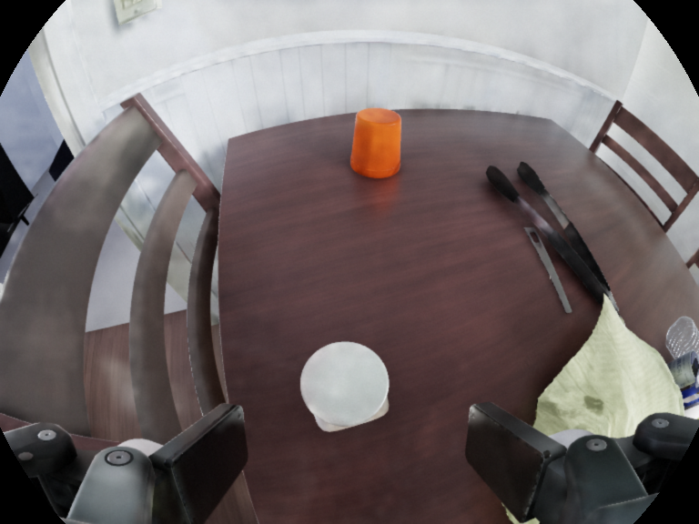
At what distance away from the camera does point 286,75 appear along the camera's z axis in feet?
1.35

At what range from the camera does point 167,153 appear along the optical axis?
1.008 feet

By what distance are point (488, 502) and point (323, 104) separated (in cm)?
65.8

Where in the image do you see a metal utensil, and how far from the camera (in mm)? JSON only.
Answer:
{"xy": [557, 286], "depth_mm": 261}

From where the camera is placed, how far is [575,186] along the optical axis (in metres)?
0.40

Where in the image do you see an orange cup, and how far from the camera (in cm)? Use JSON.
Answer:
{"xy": [382, 135], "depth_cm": 31.9}

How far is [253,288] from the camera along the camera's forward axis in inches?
10.42

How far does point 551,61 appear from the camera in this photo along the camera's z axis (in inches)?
18.17

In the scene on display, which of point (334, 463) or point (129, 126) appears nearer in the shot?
point (334, 463)

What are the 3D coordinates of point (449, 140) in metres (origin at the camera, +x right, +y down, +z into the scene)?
(0.192, -0.234, 0.453)

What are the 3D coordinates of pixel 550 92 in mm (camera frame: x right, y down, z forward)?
(631, -534, 547)

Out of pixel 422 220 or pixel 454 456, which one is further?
pixel 422 220

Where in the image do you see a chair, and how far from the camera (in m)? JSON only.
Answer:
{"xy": [69, 264], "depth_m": 0.131}

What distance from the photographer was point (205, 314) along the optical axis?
32.2 centimetres

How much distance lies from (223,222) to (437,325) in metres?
0.29

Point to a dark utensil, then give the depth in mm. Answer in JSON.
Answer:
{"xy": [586, 275], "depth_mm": 253}

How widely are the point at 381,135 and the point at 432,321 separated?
0.24 meters

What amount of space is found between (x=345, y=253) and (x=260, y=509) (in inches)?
10.54

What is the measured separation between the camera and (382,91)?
49.2 cm

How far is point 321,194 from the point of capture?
35.0 centimetres

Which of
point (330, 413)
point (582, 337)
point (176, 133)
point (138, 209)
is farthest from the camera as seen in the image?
point (138, 209)
